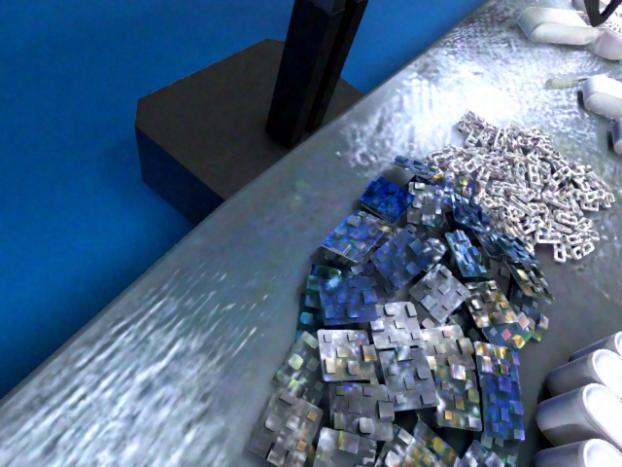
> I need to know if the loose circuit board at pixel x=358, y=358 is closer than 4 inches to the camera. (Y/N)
N.
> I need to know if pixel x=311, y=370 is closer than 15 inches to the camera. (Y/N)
Y.
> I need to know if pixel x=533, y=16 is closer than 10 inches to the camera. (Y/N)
N.
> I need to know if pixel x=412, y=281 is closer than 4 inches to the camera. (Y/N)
N.
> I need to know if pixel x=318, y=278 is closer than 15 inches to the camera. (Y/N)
Y.
